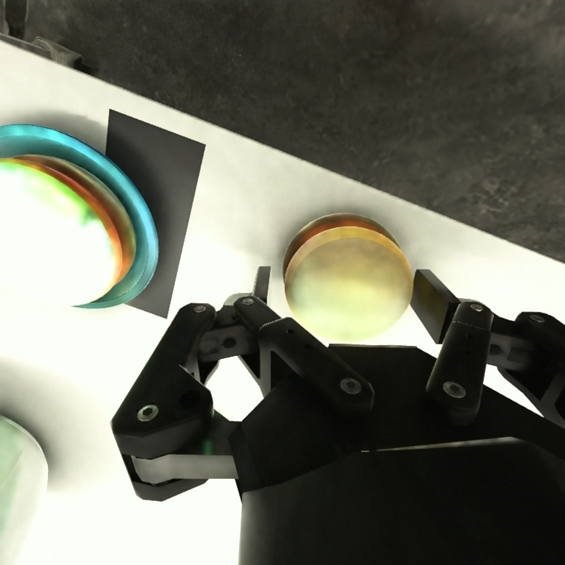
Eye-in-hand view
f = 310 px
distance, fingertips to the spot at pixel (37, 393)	9.6 inches.
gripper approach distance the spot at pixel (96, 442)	0.3 inches.
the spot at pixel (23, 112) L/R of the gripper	Left.
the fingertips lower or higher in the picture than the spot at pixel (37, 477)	Higher.
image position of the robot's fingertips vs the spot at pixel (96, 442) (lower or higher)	Higher.
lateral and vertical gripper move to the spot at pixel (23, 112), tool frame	Left: 6.2 inches, then up: 3.2 inches.
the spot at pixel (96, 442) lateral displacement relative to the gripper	Left: 7.4 inches.
